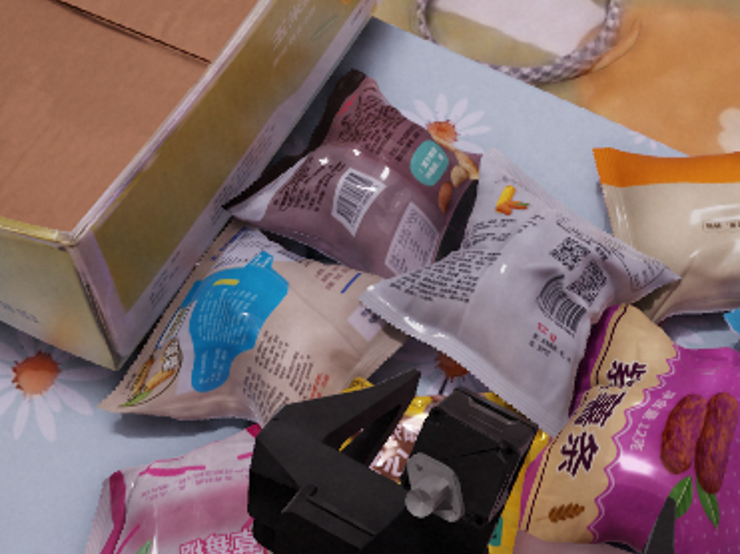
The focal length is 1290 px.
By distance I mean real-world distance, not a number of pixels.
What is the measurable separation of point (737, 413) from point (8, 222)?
1.058 ft

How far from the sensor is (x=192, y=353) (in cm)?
59.6

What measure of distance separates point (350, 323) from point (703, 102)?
1.375 feet

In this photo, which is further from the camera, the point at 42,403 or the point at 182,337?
the point at 42,403

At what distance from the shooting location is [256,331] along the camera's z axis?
1.912 ft

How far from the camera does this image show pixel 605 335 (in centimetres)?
60.1

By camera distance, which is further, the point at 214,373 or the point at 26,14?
the point at 26,14

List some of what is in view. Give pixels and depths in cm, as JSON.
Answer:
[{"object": "grey white snack bag", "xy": [533, 272], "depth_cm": 57.1}, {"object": "brown snack bag", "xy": [364, 170], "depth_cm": 62.7}]

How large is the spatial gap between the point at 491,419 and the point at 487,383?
0.839ft

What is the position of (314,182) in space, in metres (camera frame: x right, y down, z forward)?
(-0.027, -0.046, 0.631)

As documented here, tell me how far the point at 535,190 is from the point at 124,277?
203 mm

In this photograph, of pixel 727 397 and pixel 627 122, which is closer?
pixel 727 397

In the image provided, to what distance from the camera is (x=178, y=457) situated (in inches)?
23.92

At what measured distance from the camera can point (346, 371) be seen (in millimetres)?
607

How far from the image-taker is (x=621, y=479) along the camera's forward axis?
547 millimetres

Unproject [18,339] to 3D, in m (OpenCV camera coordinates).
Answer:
(-0.175, 0.031, 0.657)

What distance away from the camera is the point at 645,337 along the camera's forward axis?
591mm

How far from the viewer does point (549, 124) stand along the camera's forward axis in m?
0.703
